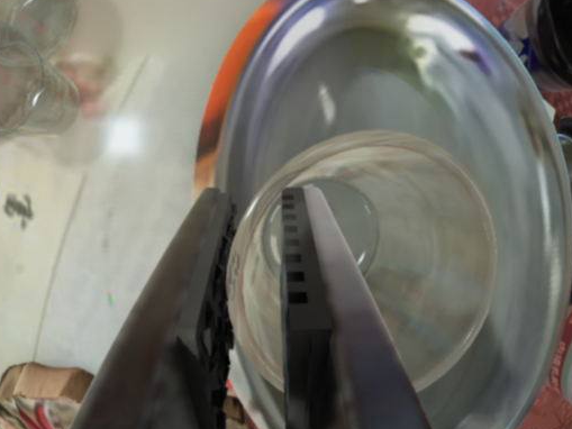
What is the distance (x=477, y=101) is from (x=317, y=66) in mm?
107

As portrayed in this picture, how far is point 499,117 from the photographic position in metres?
0.205

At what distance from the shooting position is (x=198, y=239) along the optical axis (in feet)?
0.163

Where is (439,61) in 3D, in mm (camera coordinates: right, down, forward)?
(98, -98, 207)

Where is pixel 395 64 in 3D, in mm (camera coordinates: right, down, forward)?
(67, -92, 207)

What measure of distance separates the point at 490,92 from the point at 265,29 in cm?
14.4

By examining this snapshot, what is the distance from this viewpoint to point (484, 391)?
0.765 feet

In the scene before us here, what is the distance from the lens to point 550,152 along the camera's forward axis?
0.189m

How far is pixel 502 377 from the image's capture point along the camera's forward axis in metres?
0.227

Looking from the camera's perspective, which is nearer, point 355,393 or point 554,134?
point 355,393

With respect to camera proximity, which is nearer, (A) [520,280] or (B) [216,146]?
(B) [216,146]

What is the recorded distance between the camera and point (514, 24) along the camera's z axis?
2.075 feet

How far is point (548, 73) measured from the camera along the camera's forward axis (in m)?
0.592

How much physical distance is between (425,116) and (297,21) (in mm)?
96

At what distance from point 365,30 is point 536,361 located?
0.257 meters

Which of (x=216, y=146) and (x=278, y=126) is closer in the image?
(x=216, y=146)

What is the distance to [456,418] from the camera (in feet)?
0.770
